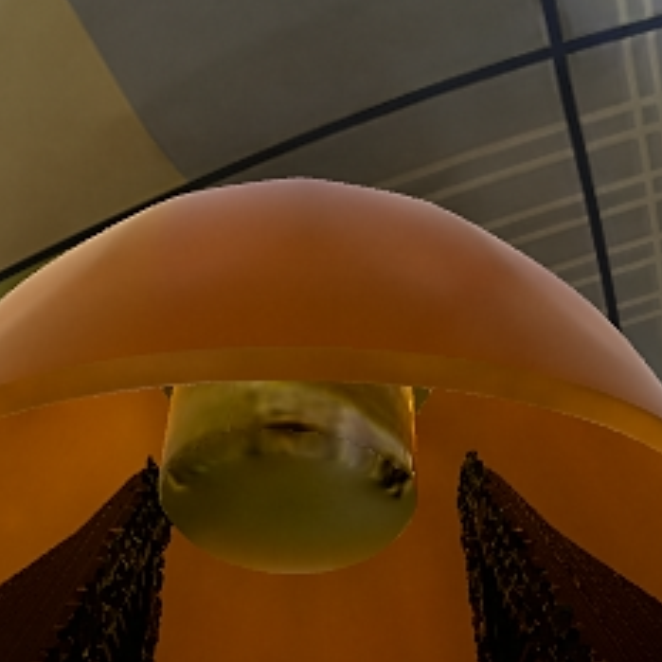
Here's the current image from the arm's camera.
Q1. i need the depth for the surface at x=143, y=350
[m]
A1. 0.058m.

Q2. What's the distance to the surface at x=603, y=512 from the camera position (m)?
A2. 0.137m.

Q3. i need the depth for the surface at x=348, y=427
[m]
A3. 0.116m.

